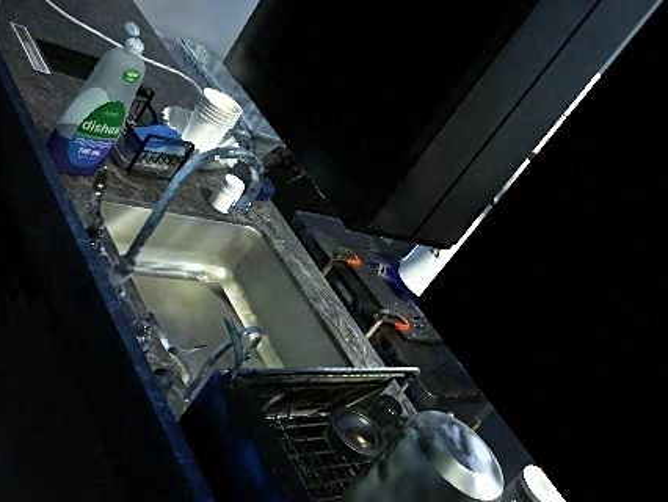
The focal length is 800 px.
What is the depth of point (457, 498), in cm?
93.8
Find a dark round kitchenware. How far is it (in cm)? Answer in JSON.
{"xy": [358, 440], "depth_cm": 111.9}
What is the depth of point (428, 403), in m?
1.667
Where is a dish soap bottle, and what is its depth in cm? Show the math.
Location: (115, 77)
Opposite edges: (63, 174), (131, 53)
Size in pixels = √((131 - 63)² + (174 - 53)²) = 139 px
Actual size ≈ 24.2 cm
Distance = focal length × actual size / size in pixels = 800 × 24.2 / 139 = 139.3 cm
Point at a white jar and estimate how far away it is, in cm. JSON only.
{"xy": [223, 198], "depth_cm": 158.2}
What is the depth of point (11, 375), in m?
1.182
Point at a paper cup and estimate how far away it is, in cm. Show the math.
Location: (225, 104)
Opposite edges: (204, 93), (241, 112)
Size in pixels = √((241 - 204)² + (112 - 93)²) = 42 px
Actual size ≈ 8.5 cm
Distance = focal length × actual size / size in pixels = 800 × 8.5 / 42 = 161.9 cm
